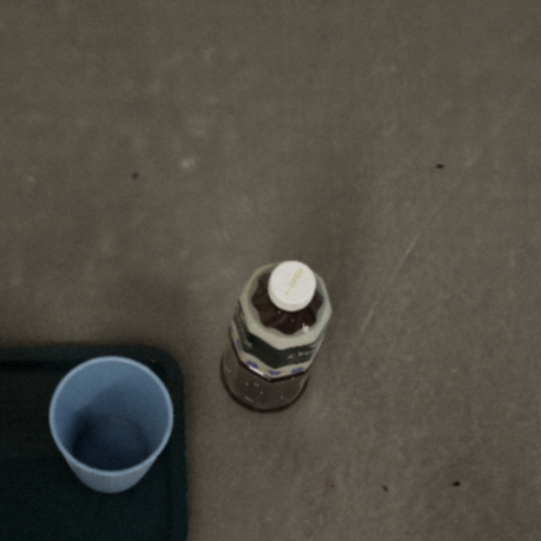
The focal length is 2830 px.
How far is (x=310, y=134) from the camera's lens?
2083mm

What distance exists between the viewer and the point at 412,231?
81.37 inches

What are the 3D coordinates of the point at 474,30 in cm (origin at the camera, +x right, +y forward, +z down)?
(15.3, 212.1, -18.0)

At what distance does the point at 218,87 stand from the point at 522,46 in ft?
0.762

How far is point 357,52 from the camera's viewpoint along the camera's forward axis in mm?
2107

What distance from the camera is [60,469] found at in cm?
198.3

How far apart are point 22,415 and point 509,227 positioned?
383mm

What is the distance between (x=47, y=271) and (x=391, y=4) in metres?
0.333

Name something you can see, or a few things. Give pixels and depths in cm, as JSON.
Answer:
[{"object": "blue cup", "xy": [118, 434], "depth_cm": 199.0}]

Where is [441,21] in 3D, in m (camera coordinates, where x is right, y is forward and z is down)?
(0.129, 2.121, -0.187)

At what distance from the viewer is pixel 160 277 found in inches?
80.26

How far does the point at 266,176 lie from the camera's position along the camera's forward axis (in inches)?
81.49

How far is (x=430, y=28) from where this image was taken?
2118 mm

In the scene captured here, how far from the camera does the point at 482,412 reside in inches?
79.87

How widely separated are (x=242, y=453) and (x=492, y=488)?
180 mm
